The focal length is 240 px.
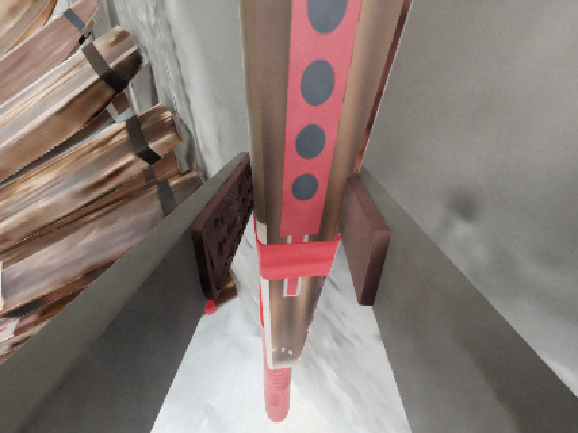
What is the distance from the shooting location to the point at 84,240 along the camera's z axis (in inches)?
14.86

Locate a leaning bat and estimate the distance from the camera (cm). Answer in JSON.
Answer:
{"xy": [31, 214], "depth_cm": 33.7}

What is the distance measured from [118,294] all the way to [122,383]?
0.01 meters

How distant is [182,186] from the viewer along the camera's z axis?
41.1 centimetres

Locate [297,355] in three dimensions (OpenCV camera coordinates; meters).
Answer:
(0.005, 0.082, 0.140)

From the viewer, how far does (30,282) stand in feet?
1.16

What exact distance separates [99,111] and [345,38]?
0.49 metres

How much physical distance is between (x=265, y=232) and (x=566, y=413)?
0.220 feet

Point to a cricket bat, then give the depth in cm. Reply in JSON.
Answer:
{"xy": [291, 127], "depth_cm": 5.8}

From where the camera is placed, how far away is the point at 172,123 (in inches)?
14.50

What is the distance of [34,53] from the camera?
1.512 feet

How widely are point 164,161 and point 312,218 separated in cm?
46.8

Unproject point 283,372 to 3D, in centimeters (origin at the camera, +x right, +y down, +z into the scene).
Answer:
(-0.5, 16.8, 25.3)

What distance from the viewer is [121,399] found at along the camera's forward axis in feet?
0.09

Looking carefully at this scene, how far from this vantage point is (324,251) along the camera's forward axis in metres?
0.09

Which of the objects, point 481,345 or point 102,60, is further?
point 102,60

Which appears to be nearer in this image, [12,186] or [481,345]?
[481,345]

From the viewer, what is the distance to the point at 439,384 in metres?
0.03

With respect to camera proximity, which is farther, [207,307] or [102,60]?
[207,307]
